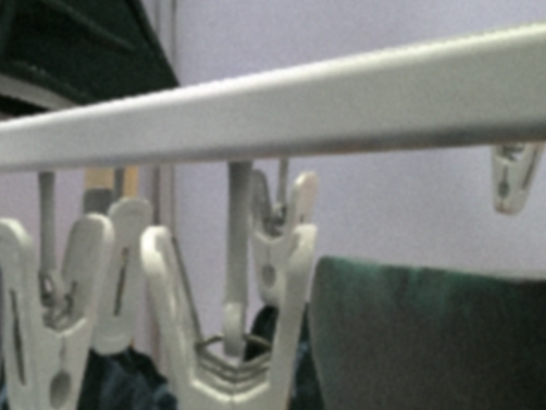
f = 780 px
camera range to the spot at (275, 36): 85.4 cm
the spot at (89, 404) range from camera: 26.9 cm
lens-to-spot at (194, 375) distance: 13.6 cm
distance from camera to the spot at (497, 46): 8.5 cm
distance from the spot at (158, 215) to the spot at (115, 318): 68.5 cm
